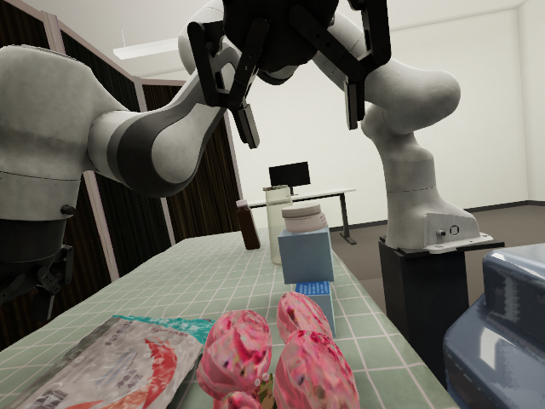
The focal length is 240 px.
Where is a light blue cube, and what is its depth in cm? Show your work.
Location: (298, 254)
Edges: (281, 257), (332, 252)
Size in pixels = √((332 - 281)² + (257 - 252)²) = 51 px
Real size ≈ 7.3 cm
Distance from the camera = focal length · real size / size in pixels = 240 · 7.3 / 51 = 34.4 cm
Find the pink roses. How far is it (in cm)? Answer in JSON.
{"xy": [244, 385], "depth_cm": 17.0}
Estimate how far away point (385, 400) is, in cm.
21.4
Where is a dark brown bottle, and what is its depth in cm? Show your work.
Location: (243, 217)
Edges: (242, 207), (254, 249)
Size in pixels = √((254 - 242)² + (249 - 207)²) = 44 px
Real size ≈ 14.7 cm
Distance from the camera = focal length · real size / size in pixels = 240 · 14.7 / 44 = 80.2 cm
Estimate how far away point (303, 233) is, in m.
0.344
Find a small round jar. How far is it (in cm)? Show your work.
Location: (320, 218)
Edges: (285, 227), (326, 219)
Size in pixels = √((326 - 285)² + (227 - 219)²) = 42 px
Real size ≈ 6.2 cm
Distance from the camera = focal length · real size / size in pixels = 240 · 6.2 / 42 = 35.4 cm
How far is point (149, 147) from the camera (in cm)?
24.9
